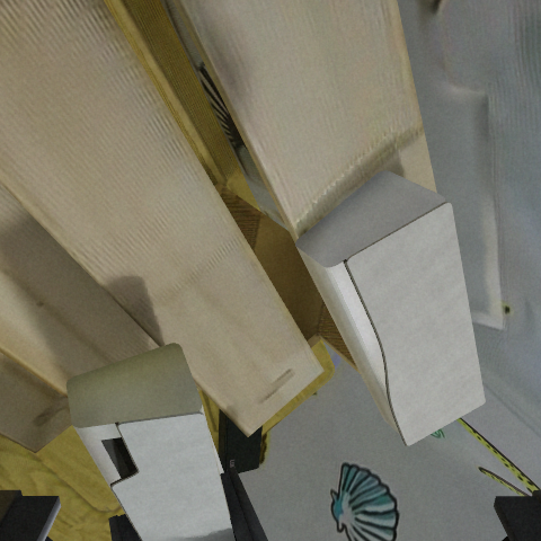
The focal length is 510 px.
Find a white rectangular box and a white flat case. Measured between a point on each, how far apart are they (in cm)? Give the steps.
White rectangular box: at (392, 315), depth: about 20.8 cm
White flat case: at (130, 441), depth: about 19.8 cm
Gap in the image plane: about 11.5 cm
Depth gap = 20.8 - 19.8 = 1.0 cm
Distance = sqrt(gap in the image plane^2 + depth gap^2) = sqrt(11.5^2 + 1.0^2) = 11.5 cm
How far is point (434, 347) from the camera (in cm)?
23.4
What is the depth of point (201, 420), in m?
0.19
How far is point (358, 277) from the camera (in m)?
0.19
